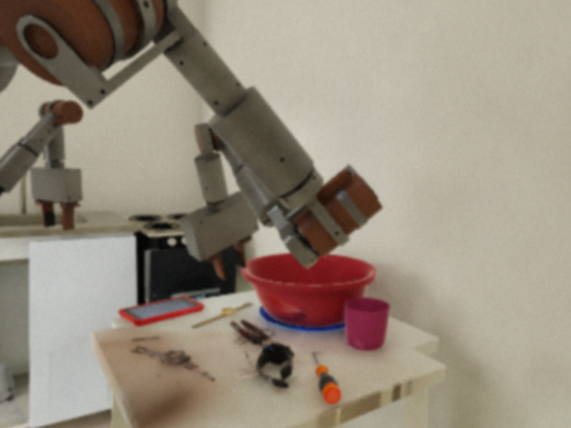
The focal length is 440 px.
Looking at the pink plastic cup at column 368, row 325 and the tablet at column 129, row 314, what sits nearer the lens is the pink plastic cup.
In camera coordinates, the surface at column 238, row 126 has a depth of 51.9 centimetres.
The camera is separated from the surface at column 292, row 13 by 160.0 centimetres.
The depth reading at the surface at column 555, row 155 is 79.8 centimetres.
